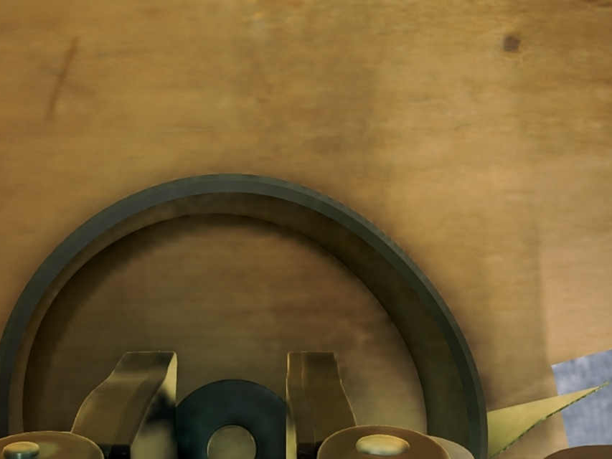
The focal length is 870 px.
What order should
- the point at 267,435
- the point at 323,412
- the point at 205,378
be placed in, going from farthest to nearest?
the point at 205,378, the point at 267,435, the point at 323,412

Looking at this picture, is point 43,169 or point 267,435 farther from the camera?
point 43,169

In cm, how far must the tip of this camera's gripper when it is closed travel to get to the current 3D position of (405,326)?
5.1

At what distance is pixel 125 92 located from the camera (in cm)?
17.6

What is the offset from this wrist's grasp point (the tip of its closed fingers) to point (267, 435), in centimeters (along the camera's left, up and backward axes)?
(-0.5, -0.3, -0.2)

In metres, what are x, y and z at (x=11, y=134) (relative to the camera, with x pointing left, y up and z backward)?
(0.059, 0.019, -0.174)

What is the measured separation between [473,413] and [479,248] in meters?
0.04

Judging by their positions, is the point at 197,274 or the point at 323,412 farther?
the point at 197,274

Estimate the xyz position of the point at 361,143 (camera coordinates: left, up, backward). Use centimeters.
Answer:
(-1.1, 1.7, -17.6)

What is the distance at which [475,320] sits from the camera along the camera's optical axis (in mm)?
174

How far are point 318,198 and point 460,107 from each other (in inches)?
1.76

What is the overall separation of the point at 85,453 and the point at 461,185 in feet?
0.37

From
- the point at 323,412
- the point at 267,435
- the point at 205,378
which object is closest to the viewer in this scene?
the point at 323,412

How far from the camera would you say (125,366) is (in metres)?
0.12

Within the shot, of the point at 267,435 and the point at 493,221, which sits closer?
the point at 267,435

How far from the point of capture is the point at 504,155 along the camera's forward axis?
17.7cm

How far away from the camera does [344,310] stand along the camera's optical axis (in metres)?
0.17

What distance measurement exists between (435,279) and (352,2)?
0.193 ft

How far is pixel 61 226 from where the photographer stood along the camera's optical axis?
173 mm

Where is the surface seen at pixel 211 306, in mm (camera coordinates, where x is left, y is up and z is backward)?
(19, -15, -172)

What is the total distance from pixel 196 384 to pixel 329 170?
0.05 m

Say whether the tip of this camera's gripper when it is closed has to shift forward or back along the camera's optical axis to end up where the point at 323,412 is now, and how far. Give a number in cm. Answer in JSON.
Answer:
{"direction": "back", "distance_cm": 2.9}

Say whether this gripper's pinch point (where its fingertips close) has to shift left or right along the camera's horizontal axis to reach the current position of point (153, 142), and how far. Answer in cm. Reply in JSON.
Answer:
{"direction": "left", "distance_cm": 2.0}

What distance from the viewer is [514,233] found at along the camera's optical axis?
175mm

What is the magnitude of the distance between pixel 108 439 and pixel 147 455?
0.01 metres

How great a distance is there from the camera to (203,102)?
0.18 meters

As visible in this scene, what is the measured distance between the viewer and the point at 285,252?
174mm
